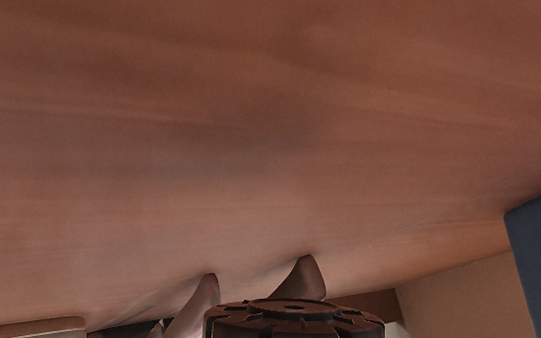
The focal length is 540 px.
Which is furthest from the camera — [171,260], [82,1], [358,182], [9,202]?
[171,260]

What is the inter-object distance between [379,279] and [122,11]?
0.644m

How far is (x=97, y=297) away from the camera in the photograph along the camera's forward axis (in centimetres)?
38.2

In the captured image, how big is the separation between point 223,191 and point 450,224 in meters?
0.259

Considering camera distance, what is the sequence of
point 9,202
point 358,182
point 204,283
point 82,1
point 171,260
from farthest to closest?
point 204,283
point 171,260
point 358,182
point 9,202
point 82,1

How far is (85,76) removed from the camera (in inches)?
4.87

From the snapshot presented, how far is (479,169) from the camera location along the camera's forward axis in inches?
11.11

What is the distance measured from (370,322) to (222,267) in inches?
9.09

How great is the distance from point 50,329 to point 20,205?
26.0 cm

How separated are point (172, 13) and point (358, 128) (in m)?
0.097

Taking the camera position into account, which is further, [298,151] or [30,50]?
[298,151]

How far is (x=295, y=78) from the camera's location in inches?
5.74

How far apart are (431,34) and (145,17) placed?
7.4 cm

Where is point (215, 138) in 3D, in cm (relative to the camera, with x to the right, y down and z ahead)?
(-1.7, -1.0, 17.2)

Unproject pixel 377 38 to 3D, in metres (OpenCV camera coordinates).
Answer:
(0.027, -0.033, 0.136)

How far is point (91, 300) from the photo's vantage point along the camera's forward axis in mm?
387

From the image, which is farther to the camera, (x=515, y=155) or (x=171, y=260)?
(x=171, y=260)

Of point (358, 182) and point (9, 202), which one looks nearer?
point (9, 202)

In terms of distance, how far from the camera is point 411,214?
1.162 feet

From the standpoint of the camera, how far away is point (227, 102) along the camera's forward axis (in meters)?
0.151

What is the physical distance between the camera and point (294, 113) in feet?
0.548

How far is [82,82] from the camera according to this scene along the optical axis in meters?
0.126

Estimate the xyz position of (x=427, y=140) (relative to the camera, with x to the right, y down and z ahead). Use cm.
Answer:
(6.4, -1.2, 21.9)
